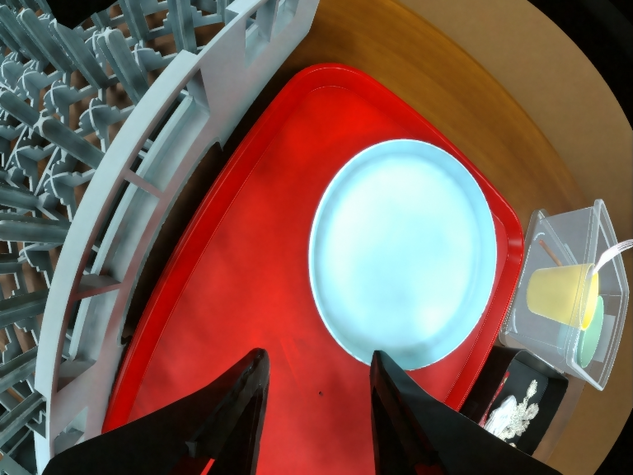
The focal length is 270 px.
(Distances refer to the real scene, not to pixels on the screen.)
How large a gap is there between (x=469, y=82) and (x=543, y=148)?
0.598 feet

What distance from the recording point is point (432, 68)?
9.65 inches

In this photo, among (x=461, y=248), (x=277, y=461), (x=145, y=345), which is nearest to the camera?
(x=145, y=345)

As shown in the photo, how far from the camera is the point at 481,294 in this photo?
22.4 cm

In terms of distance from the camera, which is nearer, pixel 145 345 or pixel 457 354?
pixel 145 345

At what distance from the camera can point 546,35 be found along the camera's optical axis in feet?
0.567

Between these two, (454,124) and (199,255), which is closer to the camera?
(199,255)

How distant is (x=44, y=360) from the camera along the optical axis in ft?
0.206

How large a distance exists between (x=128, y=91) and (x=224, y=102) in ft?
0.231

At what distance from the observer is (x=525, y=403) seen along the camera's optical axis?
0.278m

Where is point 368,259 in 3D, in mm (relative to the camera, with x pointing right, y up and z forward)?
(39, -17, 205)

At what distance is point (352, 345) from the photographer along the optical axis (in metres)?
0.190

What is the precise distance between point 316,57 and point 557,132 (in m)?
0.394

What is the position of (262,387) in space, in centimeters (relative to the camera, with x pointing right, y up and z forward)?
(-1.8, -5.1, 8.2)

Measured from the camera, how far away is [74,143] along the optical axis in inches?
3.88

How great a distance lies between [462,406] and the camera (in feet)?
0.754

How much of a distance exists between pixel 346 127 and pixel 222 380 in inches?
7.79

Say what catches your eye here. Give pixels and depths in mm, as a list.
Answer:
- white fork (604, 259): 189 mm
- white crumpled napkin (500, 415): 244 mm
- gray dishwasher rack (203, 116): 129 mm
- light blue plate (417, 261): 218 mm
